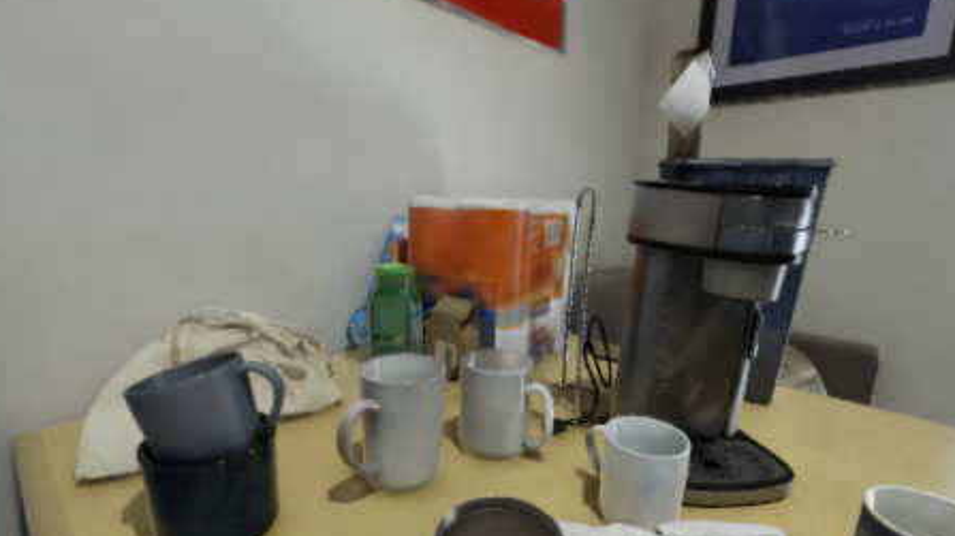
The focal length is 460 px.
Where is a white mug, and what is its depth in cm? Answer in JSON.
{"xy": [654, 447], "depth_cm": 46.0}
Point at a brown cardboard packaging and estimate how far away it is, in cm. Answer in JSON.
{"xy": [684, 120], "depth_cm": 59.2}
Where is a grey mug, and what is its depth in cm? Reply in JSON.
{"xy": [195, 428], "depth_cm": 35.2}
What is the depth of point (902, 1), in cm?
113.5
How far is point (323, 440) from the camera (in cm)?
56.4
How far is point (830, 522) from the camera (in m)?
0.443
